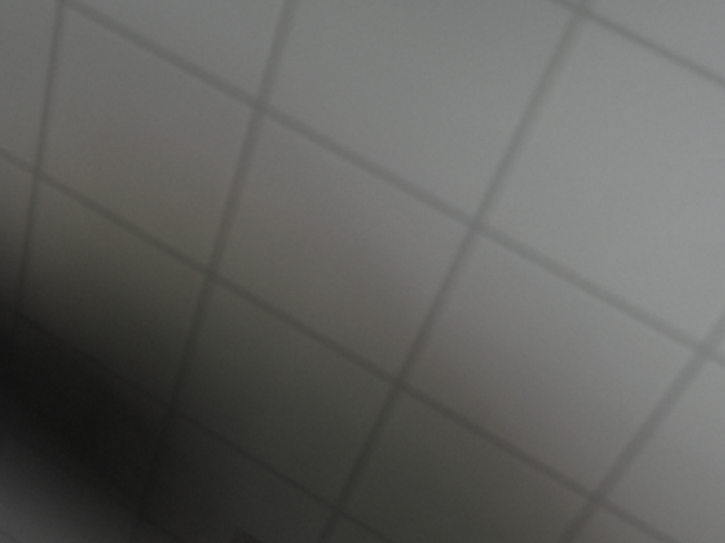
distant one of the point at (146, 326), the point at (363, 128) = the point at (146, 326)
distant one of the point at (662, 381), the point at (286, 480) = the point at (286, 480)
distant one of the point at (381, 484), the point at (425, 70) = the point at (381, 484)
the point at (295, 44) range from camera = 1.33 m
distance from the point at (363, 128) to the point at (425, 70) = 0.12 m
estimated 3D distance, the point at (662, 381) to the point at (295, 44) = 0.59 m
